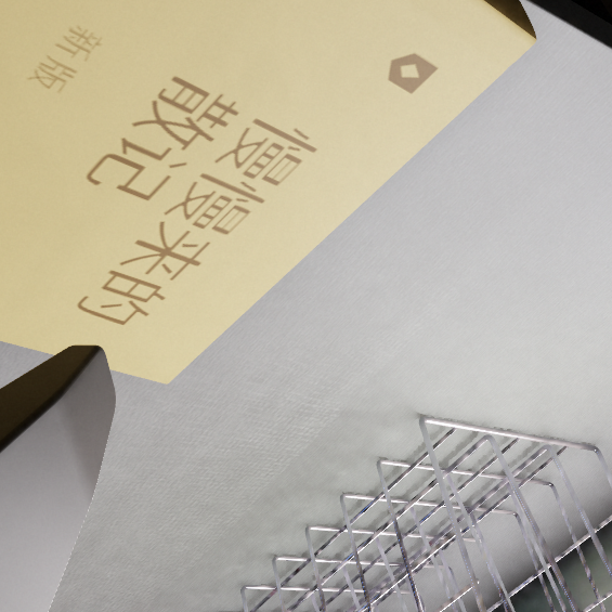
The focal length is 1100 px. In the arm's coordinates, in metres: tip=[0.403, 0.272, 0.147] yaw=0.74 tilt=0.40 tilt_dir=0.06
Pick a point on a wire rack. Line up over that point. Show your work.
Wire rack: pixel (508, 608)
Spot straight below the gripper: above the image
Error right in the image ≈ 0.054 m
Error up in the image ≈ -0.354 m
Image right, in the arm's axes = (cos(yaw), sin(yaw)) = (cos(0.74), sin(0.74)) = (0.738, 0.674)
Image up, in the arm's axes = (-sin(yaw), cos(yaw)) = (-0.674, 0.738)
Move = error right × image right + error up × image up = 0.054 × (0.738, 0.674) + (-0.354) × (-0.674, 0.738) = (0.278, -0.225) m
New position = tip + move = (0.403, 0.272) + (0.278, -0.225) = (0.681, 0.047) m
Distance to move = √(0.278² + (-0.225)²) = 0.358 m
Already lined up (within 0.02 m)? 0.358 ≥ 0.02, so no
